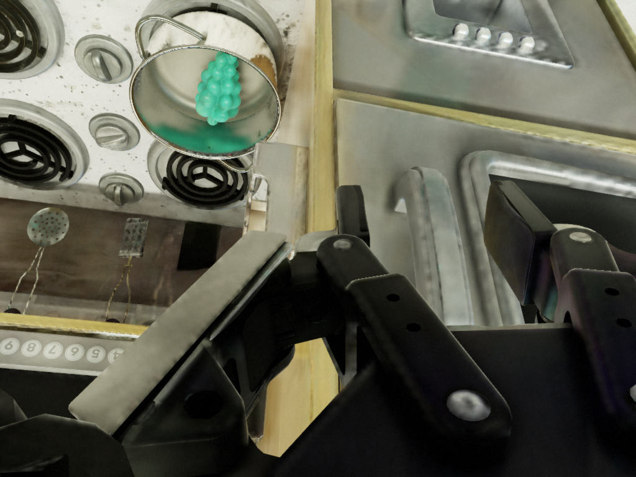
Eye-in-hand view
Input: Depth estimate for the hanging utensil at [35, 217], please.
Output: Its depth is about 61.3 centimetres.
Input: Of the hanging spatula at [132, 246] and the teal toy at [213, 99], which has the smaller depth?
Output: Pretty sure it's the teal toy.
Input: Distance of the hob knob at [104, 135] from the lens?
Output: 58.8 centimetres or so.
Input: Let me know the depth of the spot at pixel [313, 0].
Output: The spot at pixel [313, 0] sits about 40.6 centimetres away.
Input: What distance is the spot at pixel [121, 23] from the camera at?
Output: It's about 49.1 centimetres away.
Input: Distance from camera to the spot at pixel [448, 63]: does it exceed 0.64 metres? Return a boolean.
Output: false
